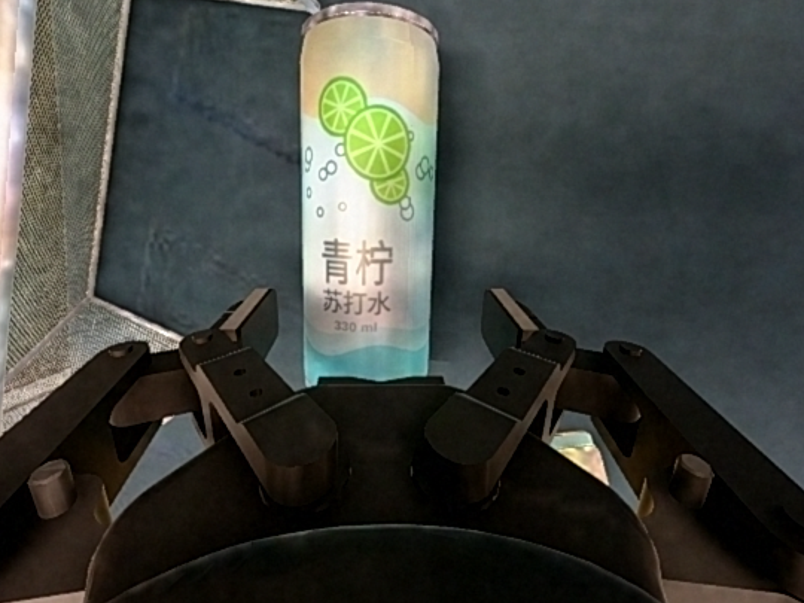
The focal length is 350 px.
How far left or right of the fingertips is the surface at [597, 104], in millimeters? 95 mm right, more or less.
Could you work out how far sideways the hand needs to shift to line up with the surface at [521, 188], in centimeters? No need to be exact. 7 cm right or so.
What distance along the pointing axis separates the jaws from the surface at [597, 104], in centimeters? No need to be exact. Approximately 2 cm.
